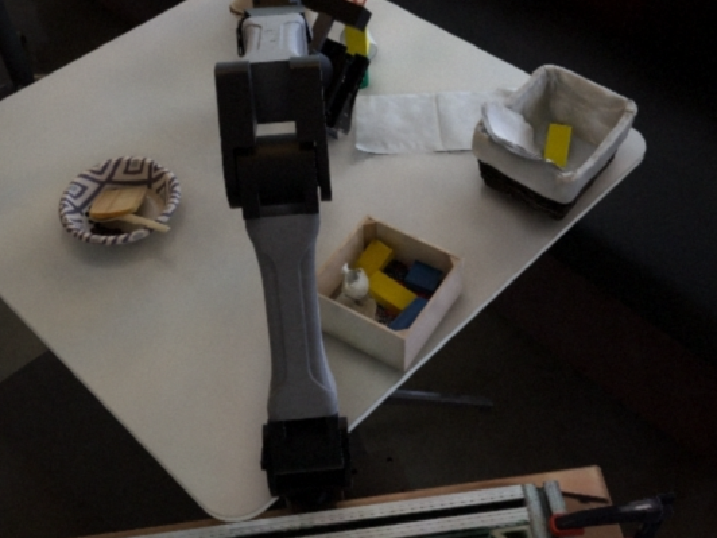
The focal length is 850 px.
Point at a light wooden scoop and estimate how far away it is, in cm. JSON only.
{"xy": [107, 206], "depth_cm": 107.6}
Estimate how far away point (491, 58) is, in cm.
129.3
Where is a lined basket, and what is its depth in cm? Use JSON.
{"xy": [593, 103], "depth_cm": 111.7}
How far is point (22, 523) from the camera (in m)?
1.133
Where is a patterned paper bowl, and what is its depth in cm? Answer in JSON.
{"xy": [147, 178], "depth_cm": 112.3}
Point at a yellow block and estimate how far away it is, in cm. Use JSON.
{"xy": [368, 262], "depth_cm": 101.1}
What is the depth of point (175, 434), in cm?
89.8
